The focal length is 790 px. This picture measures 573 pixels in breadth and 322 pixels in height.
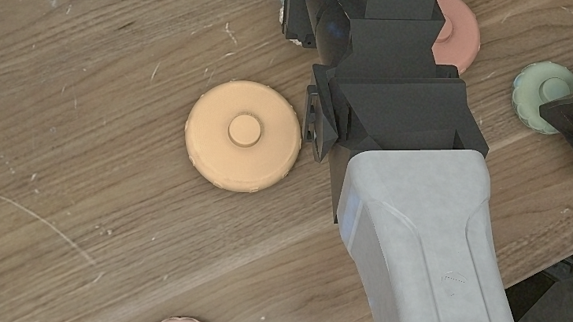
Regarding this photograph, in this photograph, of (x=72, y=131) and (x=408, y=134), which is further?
(x=72, y=131)

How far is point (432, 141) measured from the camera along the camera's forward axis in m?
0.373

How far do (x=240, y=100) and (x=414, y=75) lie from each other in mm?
246

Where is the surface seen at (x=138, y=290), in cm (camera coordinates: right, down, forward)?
(-11.4, 9.9, 60.8)

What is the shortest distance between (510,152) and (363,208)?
368 mm

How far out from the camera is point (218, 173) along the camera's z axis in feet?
2.044

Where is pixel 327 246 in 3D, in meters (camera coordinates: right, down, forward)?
(0.034, 0.069, 0.636)

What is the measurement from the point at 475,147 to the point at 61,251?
14.45 inches

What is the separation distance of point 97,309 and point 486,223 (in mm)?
360

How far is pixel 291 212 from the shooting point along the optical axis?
0.640 metres

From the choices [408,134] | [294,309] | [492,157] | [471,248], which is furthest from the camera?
[492,157]

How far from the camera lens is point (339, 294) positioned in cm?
62.6

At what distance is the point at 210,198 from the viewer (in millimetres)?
634

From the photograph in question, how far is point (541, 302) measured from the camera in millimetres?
1545

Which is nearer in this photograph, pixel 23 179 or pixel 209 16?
pixel 23 179

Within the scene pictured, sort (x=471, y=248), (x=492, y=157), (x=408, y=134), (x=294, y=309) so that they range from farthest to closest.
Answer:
(x=492, y=157), (x=294, y=309), (x=408, y=134), (x=471, y=248)

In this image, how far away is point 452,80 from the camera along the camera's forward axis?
1.291ft

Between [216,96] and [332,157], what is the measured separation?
262 millimetres

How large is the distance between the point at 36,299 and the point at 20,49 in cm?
20.3

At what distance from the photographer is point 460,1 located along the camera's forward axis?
69.3 cm

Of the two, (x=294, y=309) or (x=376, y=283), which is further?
(x=294, y=309)

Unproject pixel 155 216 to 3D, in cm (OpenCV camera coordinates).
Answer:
(-10.3, 4.4, 62.5)

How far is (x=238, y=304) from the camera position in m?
0.615
